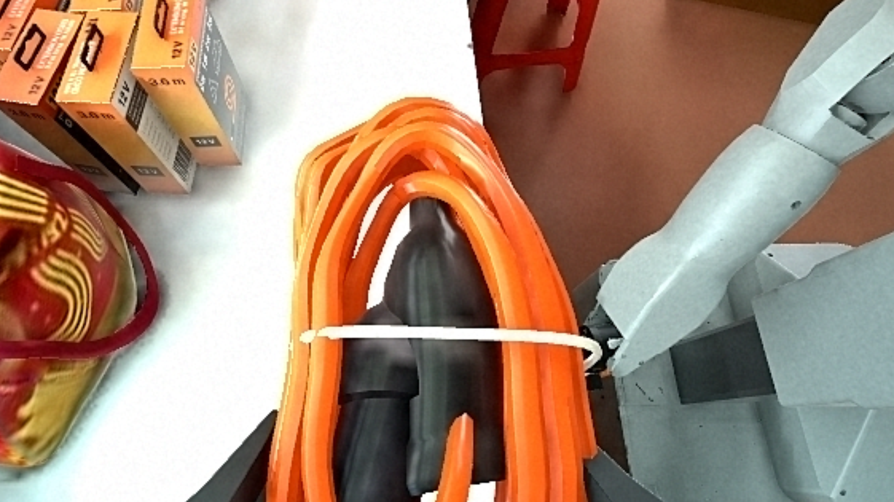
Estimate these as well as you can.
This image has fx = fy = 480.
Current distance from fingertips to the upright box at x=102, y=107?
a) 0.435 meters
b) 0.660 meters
a)
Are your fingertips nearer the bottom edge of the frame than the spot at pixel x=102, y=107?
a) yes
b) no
a)
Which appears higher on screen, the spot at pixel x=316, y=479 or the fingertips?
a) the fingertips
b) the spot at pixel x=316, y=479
a)
